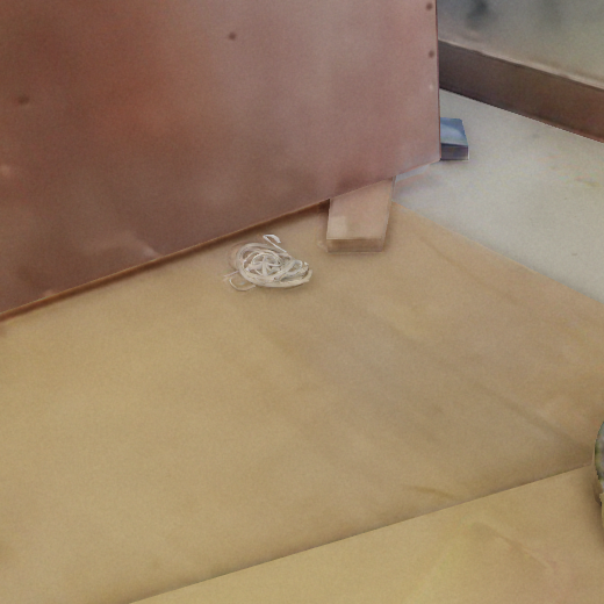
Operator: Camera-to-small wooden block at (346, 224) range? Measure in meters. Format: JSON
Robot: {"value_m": 0.903}
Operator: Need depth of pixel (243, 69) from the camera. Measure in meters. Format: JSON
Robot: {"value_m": 0.812}
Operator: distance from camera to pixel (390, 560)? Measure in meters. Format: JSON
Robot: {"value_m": 0.616}
